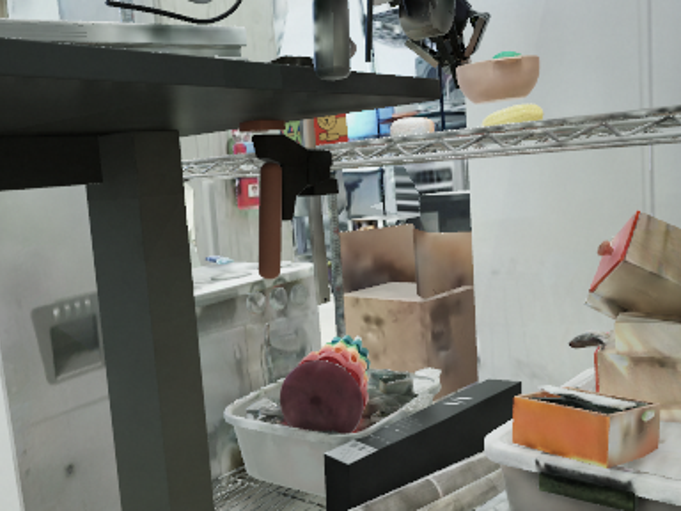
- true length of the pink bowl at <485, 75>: 4 in.
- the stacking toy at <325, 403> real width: 6 in.
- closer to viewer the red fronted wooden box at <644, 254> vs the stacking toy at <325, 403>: The red fronted wooden box.
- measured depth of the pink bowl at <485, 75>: 40 in.
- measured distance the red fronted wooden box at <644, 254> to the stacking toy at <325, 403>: 21 in.
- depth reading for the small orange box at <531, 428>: 37 in.
